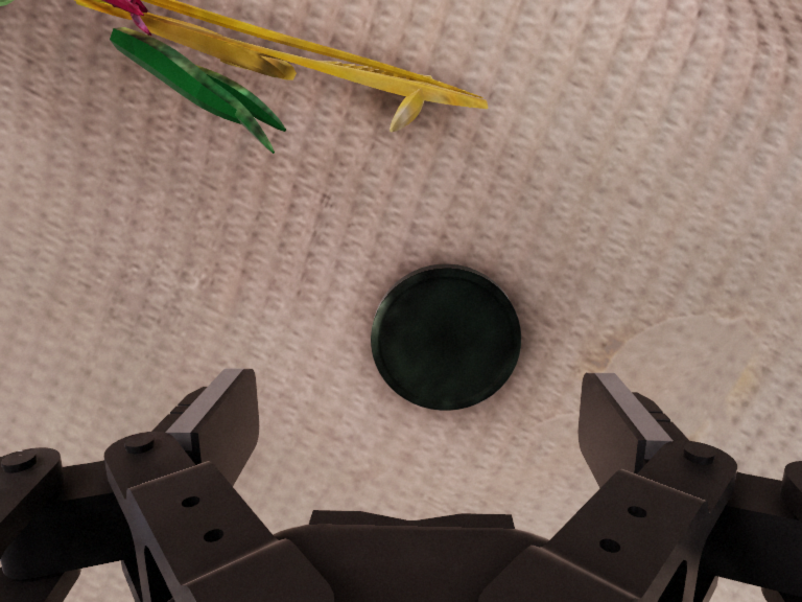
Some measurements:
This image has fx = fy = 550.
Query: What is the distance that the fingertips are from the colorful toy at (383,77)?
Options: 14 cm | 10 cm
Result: 10 cm
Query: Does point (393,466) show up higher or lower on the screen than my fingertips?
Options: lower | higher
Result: lower
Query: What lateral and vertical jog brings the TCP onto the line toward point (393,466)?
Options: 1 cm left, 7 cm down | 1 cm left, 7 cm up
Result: 1 cm left, 7 cm down
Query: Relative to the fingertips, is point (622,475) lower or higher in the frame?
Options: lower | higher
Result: lower
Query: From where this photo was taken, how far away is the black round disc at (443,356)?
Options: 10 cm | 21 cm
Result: 21 cm
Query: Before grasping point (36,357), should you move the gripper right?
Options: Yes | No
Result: No
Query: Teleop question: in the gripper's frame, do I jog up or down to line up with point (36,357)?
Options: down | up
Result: down
